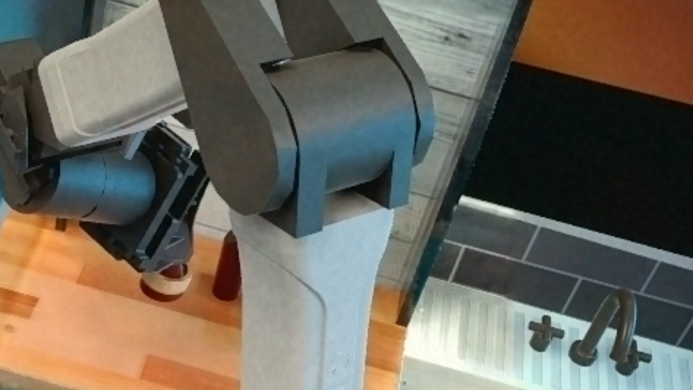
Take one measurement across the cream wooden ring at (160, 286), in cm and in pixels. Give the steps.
True size ~ 3.6 cm
Opposite edges: (149, 286), (191, 276)
Size in the image = sqrt((191 - 149)**2 + (286 - 276)**2) = 43 px
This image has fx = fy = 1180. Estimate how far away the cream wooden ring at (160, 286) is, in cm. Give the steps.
Distance from the camera = focal length * true size / size in the image = 1180 * 3.6 / 43 = 98.8 cm
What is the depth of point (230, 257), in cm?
105.3
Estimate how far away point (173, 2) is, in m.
0.527
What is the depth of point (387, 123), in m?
0.521
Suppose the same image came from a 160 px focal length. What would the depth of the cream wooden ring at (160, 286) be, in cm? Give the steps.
Distance from the camera = focal length * true size / size in the image = 160 * 3.6 / 43 = 13.4 cm
